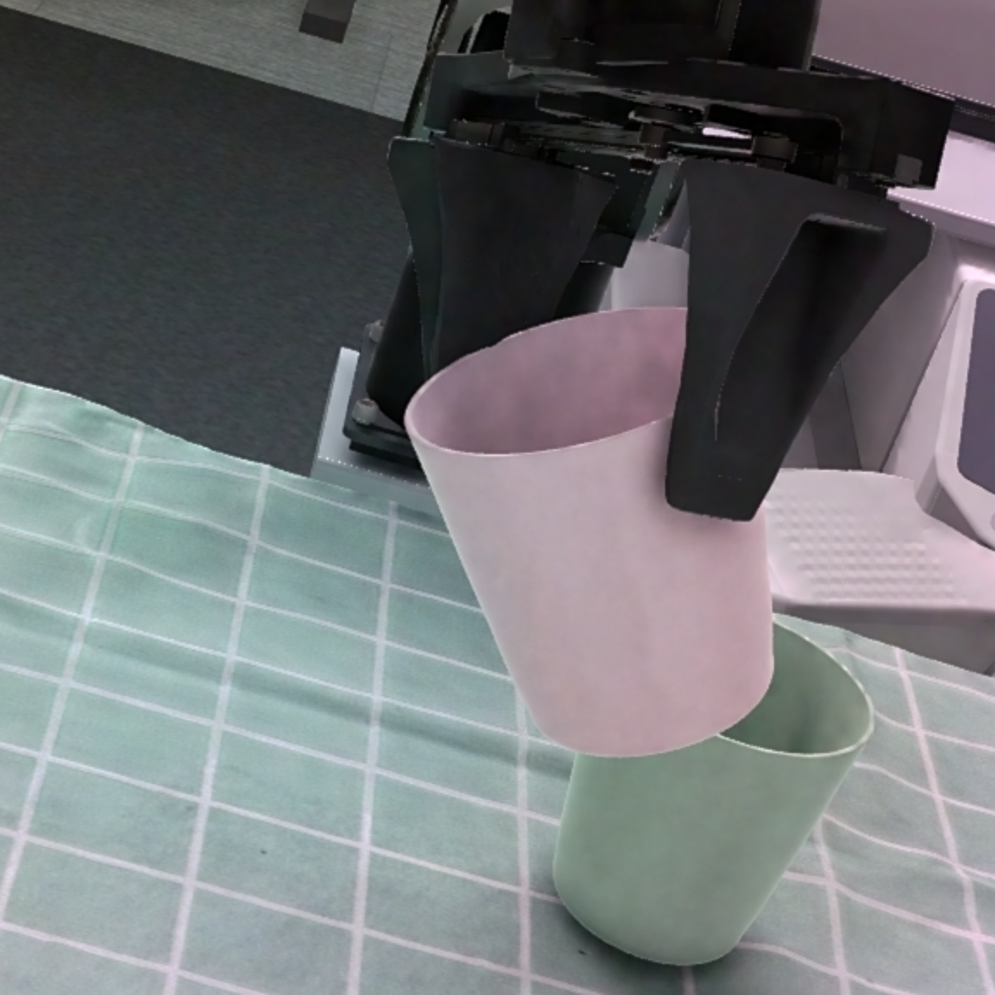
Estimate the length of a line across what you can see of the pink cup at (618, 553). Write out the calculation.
Actual size ≈ 10.4 cm
Opposite edges: (530, 328), (693, 744)
Apparent size = √((693 − 530)² + (744 − 328)²) = 447 px
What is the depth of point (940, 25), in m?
1.39
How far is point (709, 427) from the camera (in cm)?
52.0
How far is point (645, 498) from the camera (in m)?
0.53
